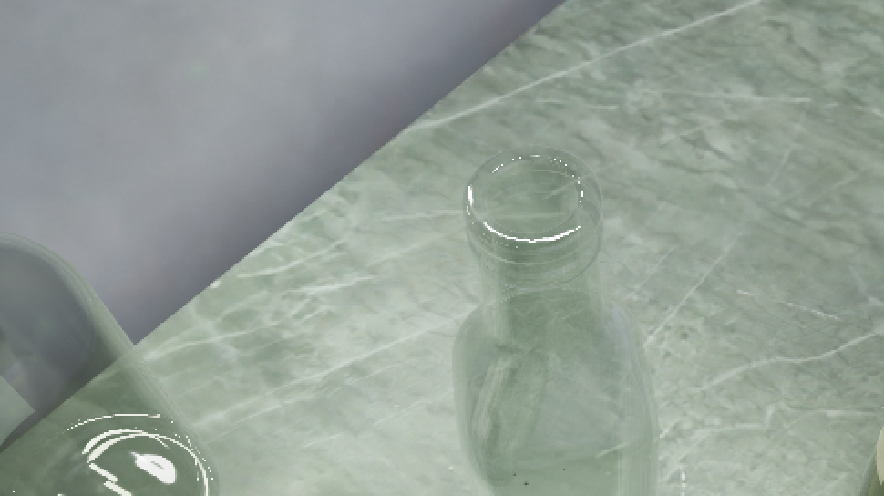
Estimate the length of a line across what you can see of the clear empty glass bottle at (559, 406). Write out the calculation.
Physical size ~ 5.2 cm
Edge pixels: (456, 423), (654, 391)
Apparent size = sqrt((654 - 456)**2 + (423 - 391)**2) = 201 px
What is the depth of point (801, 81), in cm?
59.8
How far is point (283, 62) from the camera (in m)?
0.545
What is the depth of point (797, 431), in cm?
48.4
